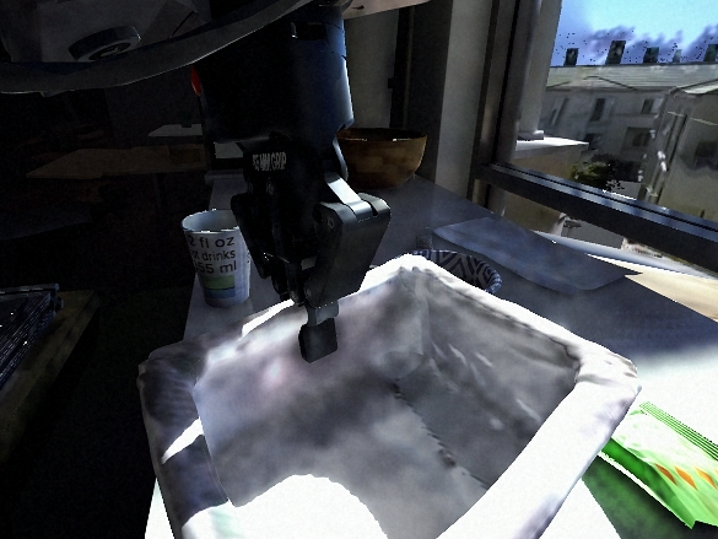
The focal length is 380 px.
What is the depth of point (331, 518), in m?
0.169
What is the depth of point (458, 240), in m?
0.707
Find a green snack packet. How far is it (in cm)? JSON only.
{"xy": [664, 454], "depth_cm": 27.8}
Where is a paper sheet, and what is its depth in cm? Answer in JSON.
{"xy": [571, 264], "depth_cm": 61.8}
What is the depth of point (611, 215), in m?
0.734
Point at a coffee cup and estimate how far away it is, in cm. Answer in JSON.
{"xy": [223, 287], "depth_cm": 48.7}
